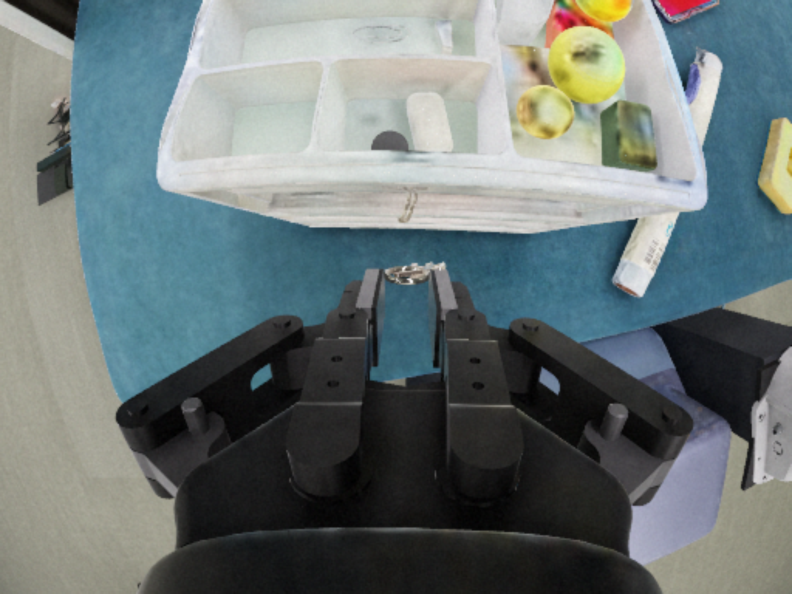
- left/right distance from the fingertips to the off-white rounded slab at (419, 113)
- About 0.5 cm to the right, I think.
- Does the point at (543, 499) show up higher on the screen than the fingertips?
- No.
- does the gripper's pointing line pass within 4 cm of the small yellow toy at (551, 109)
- no
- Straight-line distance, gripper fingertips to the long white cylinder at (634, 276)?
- About 28.5 cm straight-line.
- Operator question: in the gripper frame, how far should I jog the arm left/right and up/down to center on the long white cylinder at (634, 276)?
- The sideways and vertical offset from the gripper's axis to the long white cylinder at (634, 276) is 21.6 cm to the right and 5.7 cm down.
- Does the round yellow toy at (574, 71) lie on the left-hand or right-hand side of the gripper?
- Should be right.
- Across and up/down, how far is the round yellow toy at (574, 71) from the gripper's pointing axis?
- Shift 6.5 cm to the right and 9.1 cm up.
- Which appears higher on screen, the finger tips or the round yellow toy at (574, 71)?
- In the image, the round yellow toy at (574, 71) appears higher than the finger tips.
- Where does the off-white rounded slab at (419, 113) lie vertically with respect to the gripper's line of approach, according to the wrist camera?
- Go 6.9 cm up.
